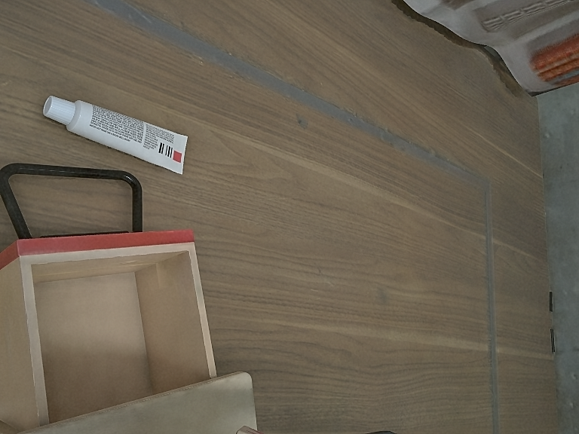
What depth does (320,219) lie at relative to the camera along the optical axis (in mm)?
584

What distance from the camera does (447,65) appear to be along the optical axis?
835 mm

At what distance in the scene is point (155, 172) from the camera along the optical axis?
454 millimetres

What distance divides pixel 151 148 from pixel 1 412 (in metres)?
0.222

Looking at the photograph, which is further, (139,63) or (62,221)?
(139,63)

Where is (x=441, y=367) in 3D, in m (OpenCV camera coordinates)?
(0.204, 0.202, 0.699)

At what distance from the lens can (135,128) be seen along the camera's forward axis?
42.6 cm

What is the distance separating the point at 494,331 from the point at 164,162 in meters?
0.599

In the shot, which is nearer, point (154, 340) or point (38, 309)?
point (38, 309)

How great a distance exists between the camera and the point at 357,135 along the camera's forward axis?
652 mm

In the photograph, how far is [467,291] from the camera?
0.774 metres

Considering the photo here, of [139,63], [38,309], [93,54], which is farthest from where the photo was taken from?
[139,63]

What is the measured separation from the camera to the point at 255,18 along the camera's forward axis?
0.563 metres

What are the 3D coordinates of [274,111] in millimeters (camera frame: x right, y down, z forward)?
(-17, -114, 561)

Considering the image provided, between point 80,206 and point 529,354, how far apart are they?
2.543 ft

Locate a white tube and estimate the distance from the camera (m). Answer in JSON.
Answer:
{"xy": [84, 125], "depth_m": 0.395}

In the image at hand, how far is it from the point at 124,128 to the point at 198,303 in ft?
0.525

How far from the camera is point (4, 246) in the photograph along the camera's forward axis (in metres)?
0.365
